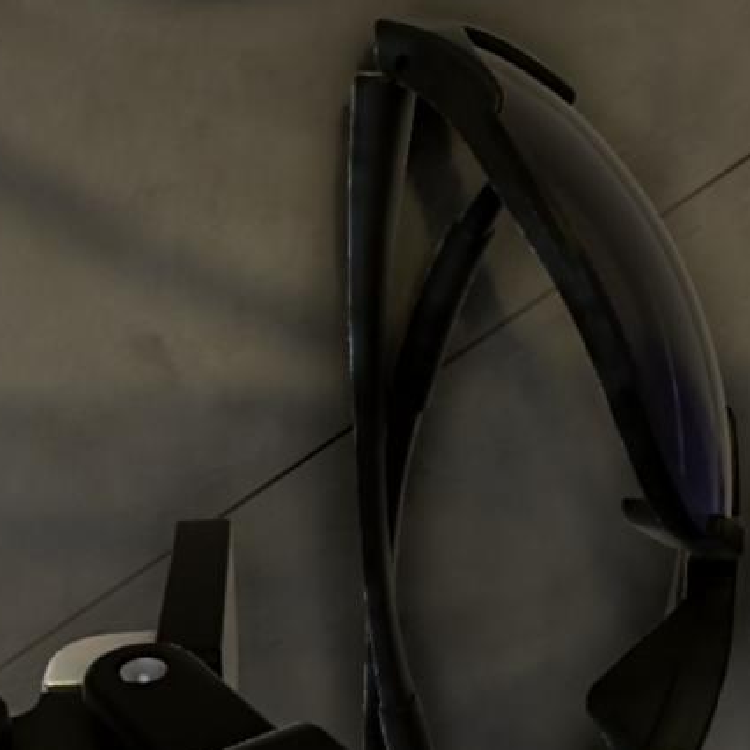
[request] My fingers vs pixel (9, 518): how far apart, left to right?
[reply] Left by 6.7 cm.
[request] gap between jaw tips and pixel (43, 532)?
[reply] ~6.3 cm.
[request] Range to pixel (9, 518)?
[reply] ~17.5 cm.
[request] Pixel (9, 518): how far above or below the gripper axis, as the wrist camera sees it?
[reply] Up by 0.3 cm.
